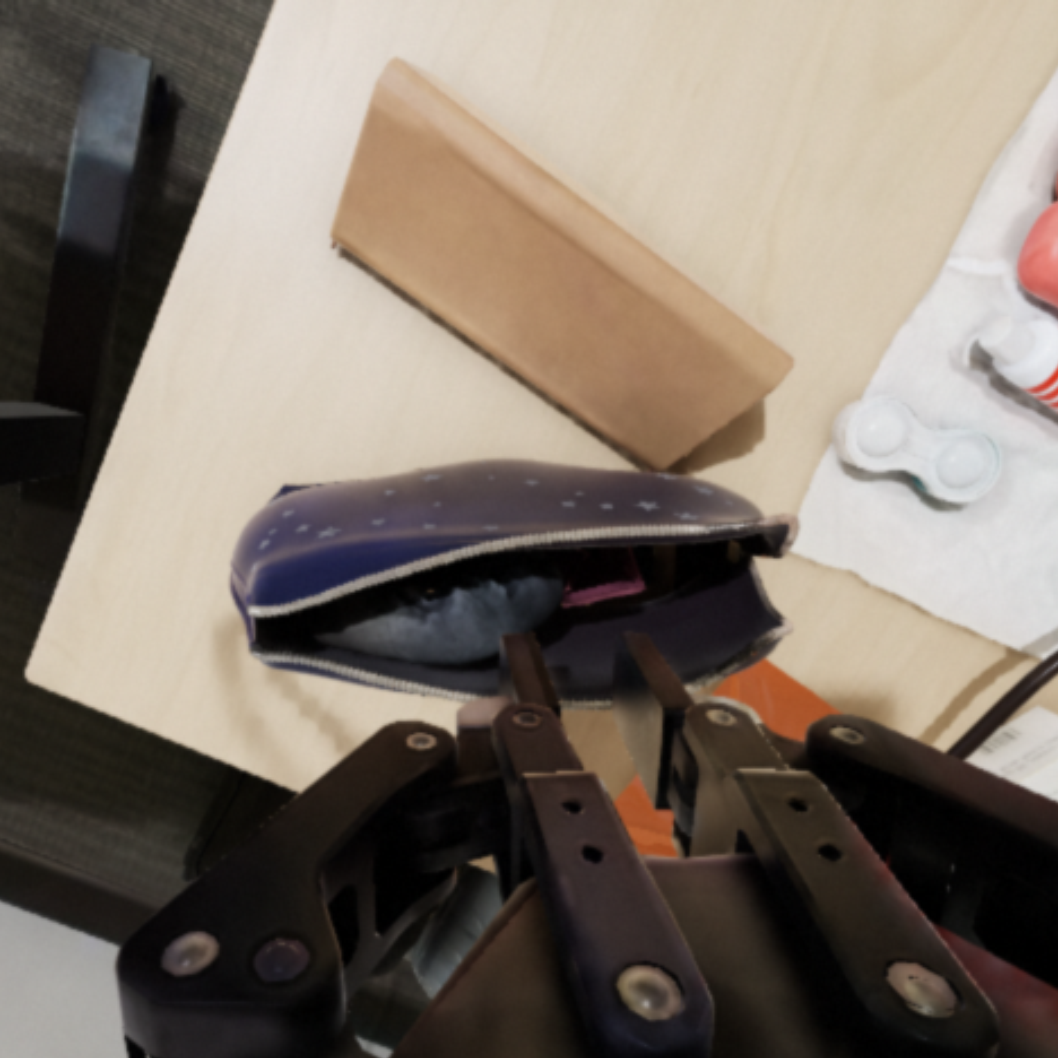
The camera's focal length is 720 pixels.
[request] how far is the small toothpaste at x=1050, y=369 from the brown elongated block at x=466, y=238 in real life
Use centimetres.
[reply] Around 22.9 cm.
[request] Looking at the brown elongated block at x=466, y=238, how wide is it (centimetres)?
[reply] 6.5 cm
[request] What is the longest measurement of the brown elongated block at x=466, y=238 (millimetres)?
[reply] Around 159 mm, longest side.
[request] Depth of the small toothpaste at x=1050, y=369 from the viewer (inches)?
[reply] That's 10.9 in.
